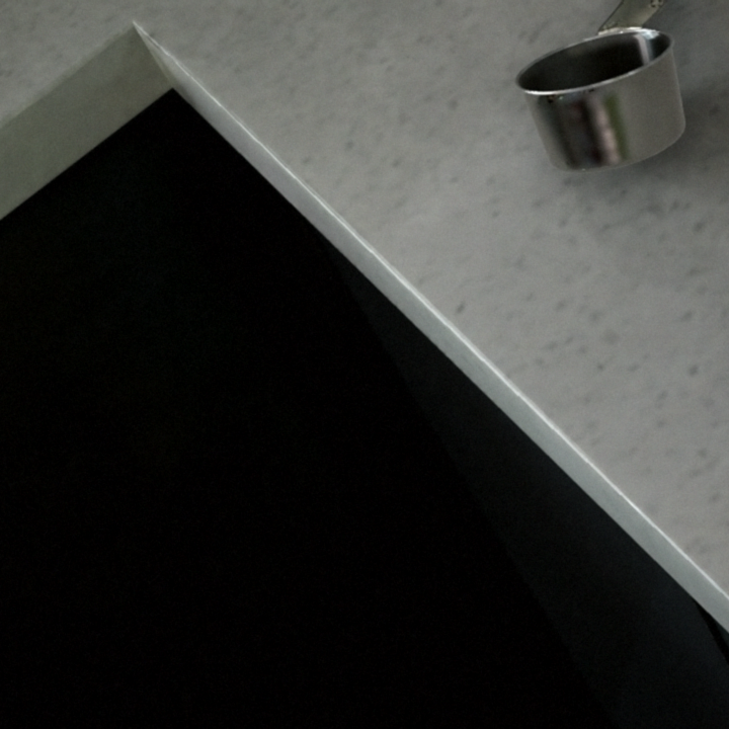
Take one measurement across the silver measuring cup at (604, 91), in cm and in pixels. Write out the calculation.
True size ≈ 5.0 cm
Edge pixels: (533, 123), (674, 61)
Apparent size = √((674 - 533)² + (123 - 61)²) = 154 px
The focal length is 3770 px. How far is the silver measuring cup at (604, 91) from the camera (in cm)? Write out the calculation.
Depth = focal length · true size / apparent size = 3770 · 5.0 / 154 = 122.4 cm
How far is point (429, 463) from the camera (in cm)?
163.9
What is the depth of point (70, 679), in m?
1.595
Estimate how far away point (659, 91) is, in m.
1.233
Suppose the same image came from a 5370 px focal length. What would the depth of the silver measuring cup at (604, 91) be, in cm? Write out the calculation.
Depth = focal length · true size / apparent size = 5370 · 5.0 / 154 = 174.4 cm
